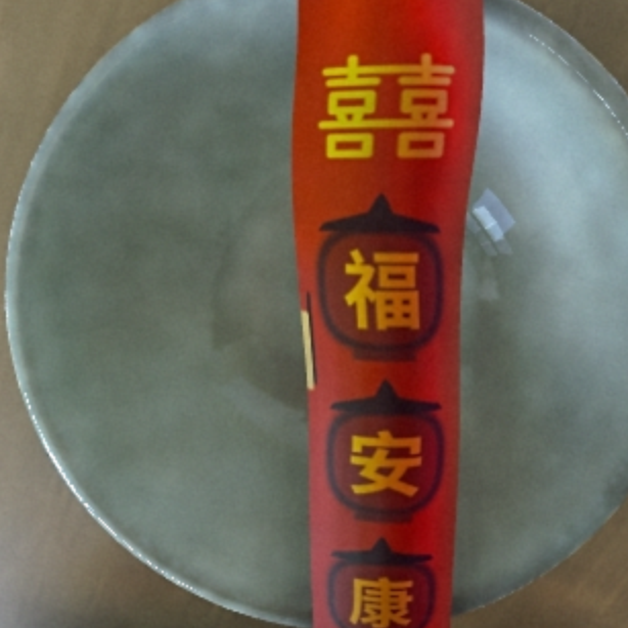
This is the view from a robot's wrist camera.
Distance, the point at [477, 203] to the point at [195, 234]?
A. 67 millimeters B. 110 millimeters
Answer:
A
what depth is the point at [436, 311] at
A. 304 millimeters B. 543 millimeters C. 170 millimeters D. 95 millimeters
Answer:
D
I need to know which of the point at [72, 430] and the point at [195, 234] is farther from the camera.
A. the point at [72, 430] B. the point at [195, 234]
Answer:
B
